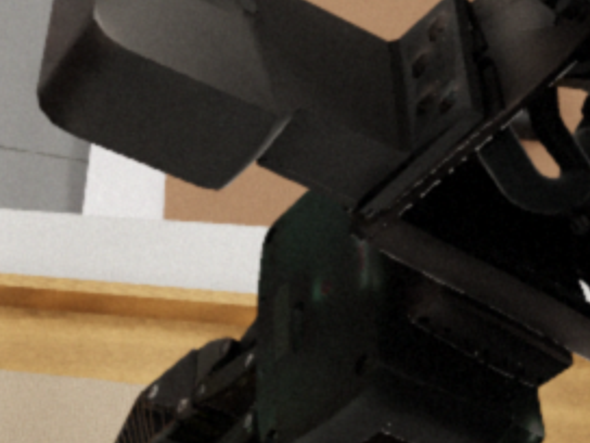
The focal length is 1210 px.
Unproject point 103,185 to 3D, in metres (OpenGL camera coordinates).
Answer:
(-0.258, 0.048, -1.613)

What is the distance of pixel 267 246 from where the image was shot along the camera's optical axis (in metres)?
0.351

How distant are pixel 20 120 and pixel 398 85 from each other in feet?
5.282

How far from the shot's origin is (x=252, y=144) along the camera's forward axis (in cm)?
24.6

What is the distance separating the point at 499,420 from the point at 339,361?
42mm

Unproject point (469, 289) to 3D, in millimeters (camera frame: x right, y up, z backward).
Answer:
(40, -16, -285)

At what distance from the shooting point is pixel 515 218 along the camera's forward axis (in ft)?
1.043

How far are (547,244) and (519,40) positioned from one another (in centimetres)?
8.4

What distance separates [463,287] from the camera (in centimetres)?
28.4

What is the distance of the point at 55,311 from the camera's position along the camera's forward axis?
602 millimetres

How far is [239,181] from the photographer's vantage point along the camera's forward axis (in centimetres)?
163.6

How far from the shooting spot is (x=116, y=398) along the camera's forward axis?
0.563 meters

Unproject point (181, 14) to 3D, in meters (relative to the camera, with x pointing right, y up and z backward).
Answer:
(-0.023, 0.041, -0.241)

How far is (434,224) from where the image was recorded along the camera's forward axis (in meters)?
0.272

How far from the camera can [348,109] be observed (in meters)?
0.253
